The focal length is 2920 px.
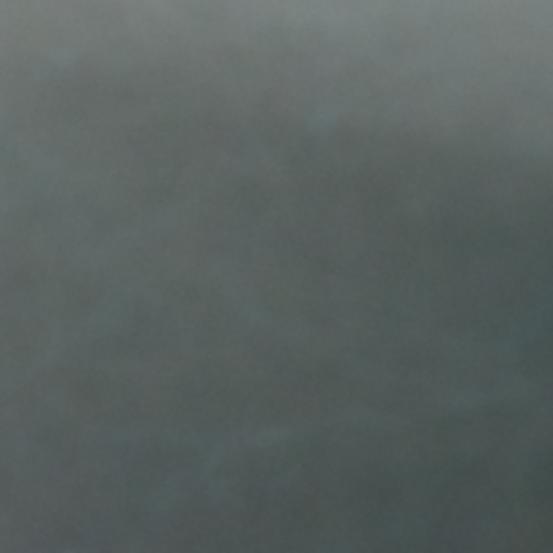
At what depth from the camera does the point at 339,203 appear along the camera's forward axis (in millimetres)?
453

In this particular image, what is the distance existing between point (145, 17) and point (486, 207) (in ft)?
0.559

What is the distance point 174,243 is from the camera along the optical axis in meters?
0.438

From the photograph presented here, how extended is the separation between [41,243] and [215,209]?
0.095 ft

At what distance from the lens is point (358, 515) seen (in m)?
0.328

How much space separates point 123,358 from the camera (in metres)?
0.387

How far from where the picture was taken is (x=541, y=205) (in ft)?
1.458

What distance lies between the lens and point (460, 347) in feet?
1.252

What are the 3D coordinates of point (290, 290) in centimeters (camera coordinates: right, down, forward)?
(0.2, 0.2, 41.1)

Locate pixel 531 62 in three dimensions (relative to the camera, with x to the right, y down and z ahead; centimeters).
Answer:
(4.7, -4.0, 53.7)

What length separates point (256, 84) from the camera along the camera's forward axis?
21.06 inches

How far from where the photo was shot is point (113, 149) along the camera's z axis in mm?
495

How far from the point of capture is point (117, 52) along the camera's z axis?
1.869ft

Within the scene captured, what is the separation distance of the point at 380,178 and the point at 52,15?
0.160m

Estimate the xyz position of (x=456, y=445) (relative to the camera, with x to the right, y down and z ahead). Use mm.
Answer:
(21, 20, 347)
